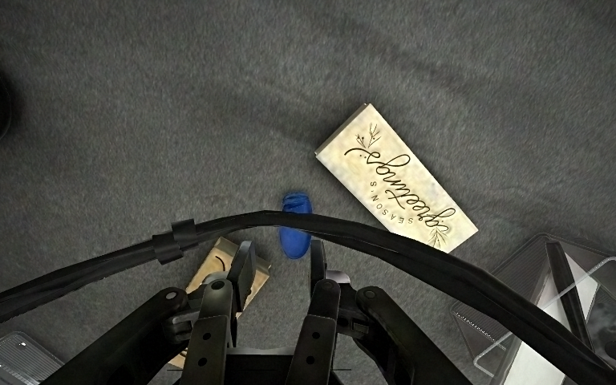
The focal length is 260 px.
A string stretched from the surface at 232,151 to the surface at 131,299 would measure 18.1 cm.
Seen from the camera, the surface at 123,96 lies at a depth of 18.8 cm.
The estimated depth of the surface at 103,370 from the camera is 8.4 cm.
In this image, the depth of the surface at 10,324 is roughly 25.4 cm.
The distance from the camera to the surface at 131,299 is 25.0 cm.
